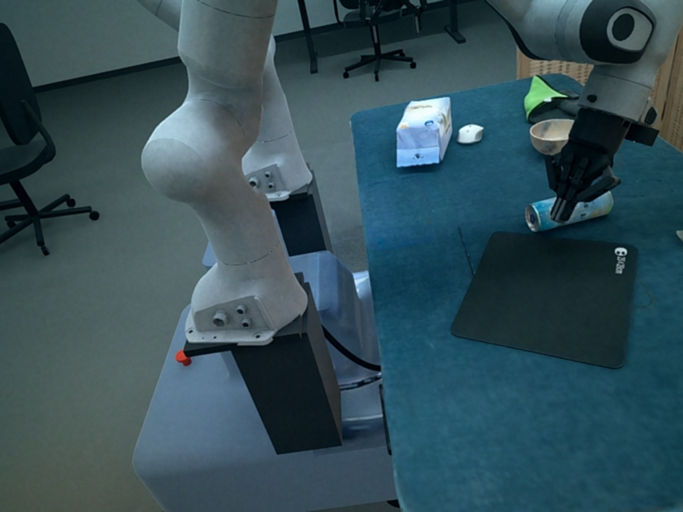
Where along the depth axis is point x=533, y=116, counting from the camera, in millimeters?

approximately 1386 millimeters

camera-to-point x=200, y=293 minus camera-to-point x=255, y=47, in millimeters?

approximately 249 millimeters

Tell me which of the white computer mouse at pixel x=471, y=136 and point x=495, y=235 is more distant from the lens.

the white computer mouse at pixel x=471, y=136

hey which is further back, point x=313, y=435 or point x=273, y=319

point x=313, y=435

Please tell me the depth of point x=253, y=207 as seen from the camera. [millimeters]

approximately 759 millimeters

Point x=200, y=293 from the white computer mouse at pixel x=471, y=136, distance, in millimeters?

approximately 826 millimeters

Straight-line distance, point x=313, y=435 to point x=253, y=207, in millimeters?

approximately 521 millimeters

